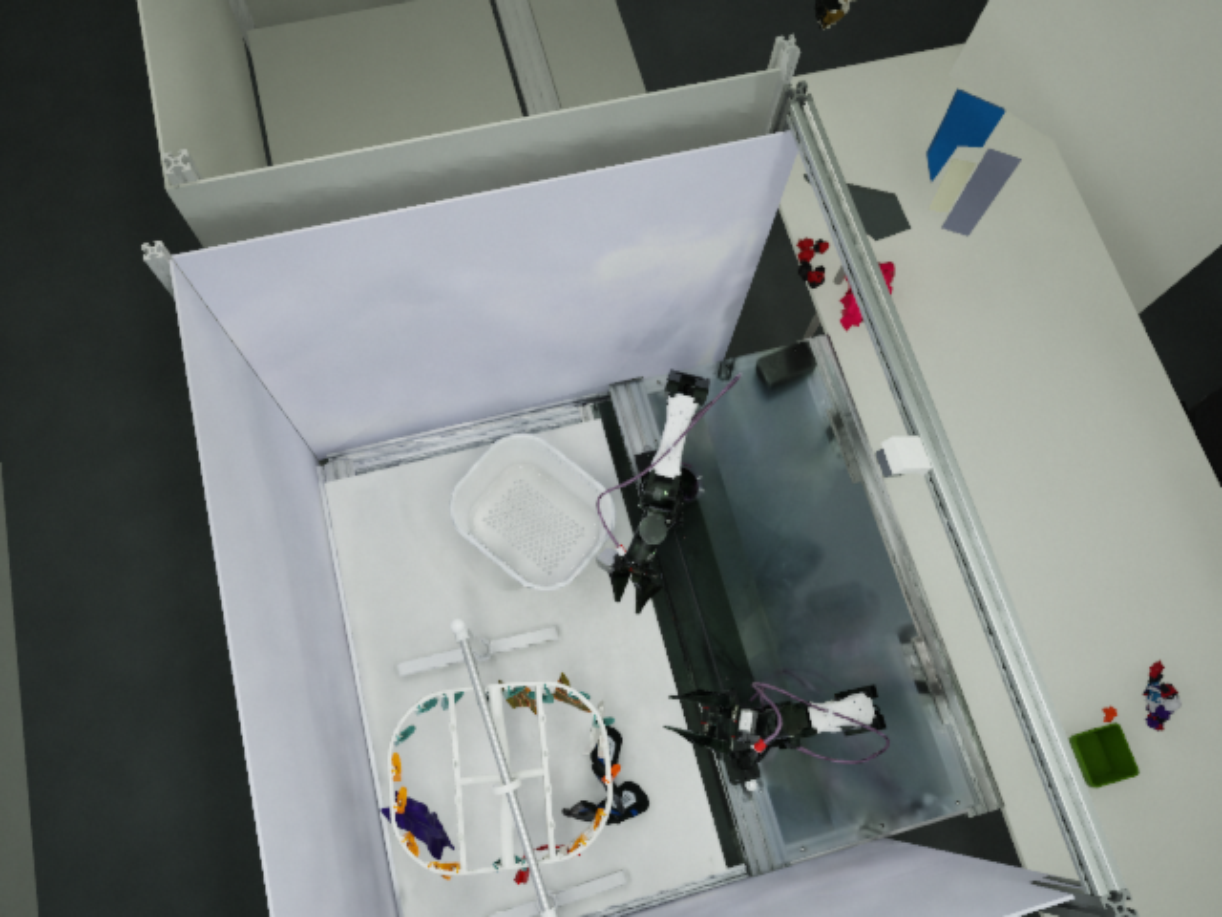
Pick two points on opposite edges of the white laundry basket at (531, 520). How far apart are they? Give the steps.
Physical size ≈ 35.0 cm
Edge pixels: (475, 463), (591, 559)
Apparent size = √((591 - 475)² + (559 - 463)²) = 151 px
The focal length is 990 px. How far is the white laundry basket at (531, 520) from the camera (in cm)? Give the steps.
Depth = focal length × physical size / apparent size = 990 × 35.0 / 151 = 229.5 cm
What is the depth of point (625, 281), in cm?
203.3
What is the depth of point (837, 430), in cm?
252.7
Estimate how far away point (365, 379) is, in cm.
213.7
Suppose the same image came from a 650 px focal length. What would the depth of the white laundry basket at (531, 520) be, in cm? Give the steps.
Depth = focal length × physical size / apparent size = 650 × 35.0 / 151 = 150.7 cm
